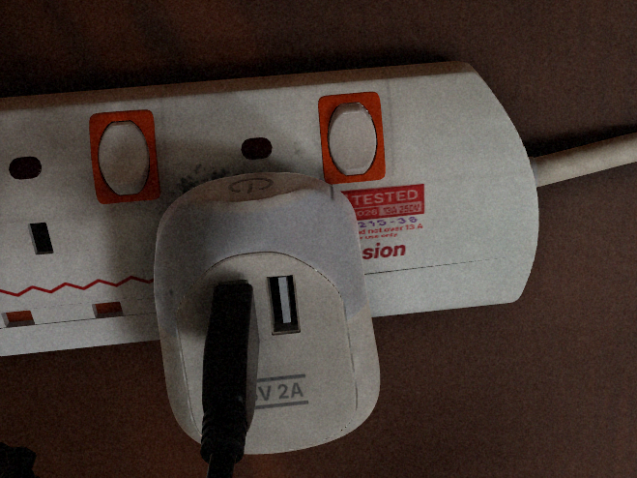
Taken left-right from the claw, the black cable seen at (226,458) is located 2.0 centimetres left.
The point at (108,207) has a depth from the camera of 18.1 centimetres.
The side of the gripper that the black plug seen at (222,417) is on is the left.
